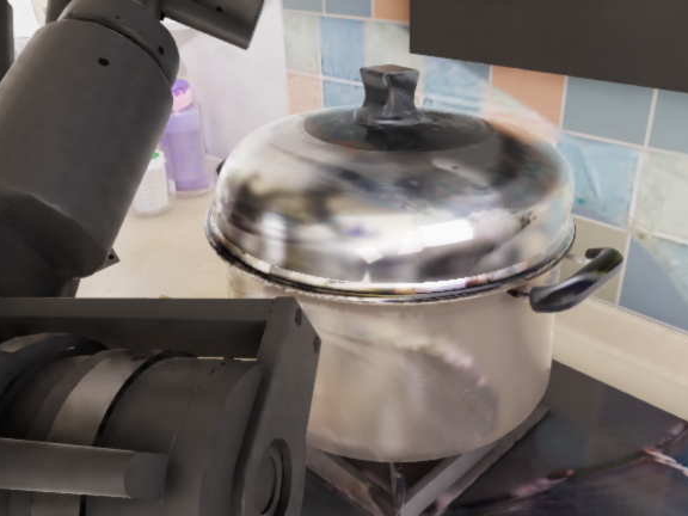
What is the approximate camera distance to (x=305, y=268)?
42.0 cm

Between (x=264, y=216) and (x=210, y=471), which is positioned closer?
(x=210, y=471)

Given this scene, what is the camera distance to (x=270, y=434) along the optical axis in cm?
16.8

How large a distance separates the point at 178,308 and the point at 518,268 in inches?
11.38

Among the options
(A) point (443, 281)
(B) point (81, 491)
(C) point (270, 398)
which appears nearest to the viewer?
(B) point (81, 491)

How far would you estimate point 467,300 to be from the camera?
41.9 cm

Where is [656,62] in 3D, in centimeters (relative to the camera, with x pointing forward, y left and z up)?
(57.6, -29.1, 18.2)

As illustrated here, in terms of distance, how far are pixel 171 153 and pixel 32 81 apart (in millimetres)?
941

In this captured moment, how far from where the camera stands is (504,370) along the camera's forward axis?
469 millimetres

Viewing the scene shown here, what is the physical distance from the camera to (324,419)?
47.9cm

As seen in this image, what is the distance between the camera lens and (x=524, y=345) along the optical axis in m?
0.474

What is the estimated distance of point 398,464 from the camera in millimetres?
488

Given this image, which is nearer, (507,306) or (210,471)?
(210,471)

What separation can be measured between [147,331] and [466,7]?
0.622 meters

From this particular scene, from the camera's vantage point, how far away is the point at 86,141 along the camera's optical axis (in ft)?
0.824

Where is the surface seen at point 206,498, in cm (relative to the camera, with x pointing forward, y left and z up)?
(14.4, 3.1, -5.4)

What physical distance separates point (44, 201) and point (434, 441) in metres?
0.335
